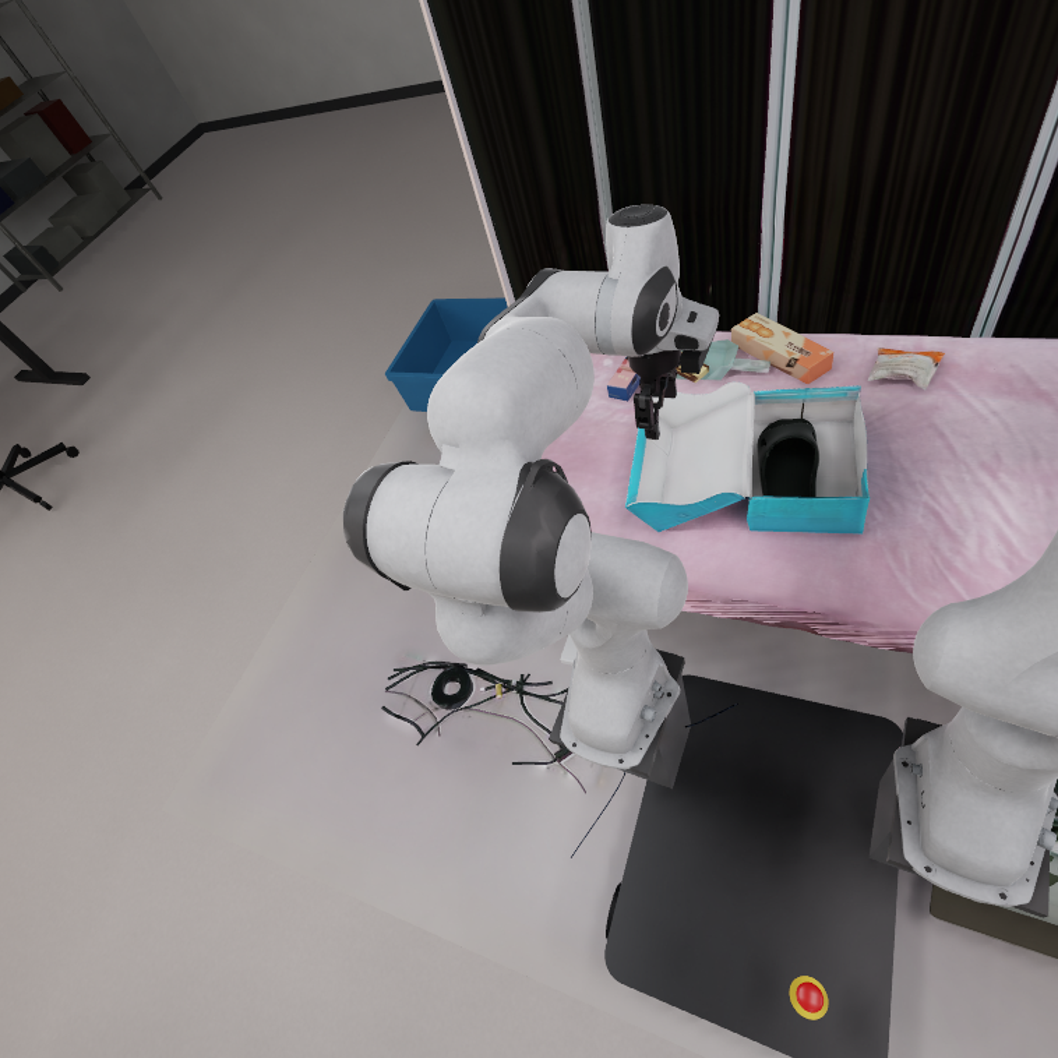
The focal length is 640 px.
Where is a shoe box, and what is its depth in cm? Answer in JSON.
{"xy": [699, 469], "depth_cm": 126.3}
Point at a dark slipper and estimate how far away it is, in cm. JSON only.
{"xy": [789, 451], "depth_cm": 126.5}
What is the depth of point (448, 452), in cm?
52.2
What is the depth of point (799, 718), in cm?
153.0
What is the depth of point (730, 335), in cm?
153.6
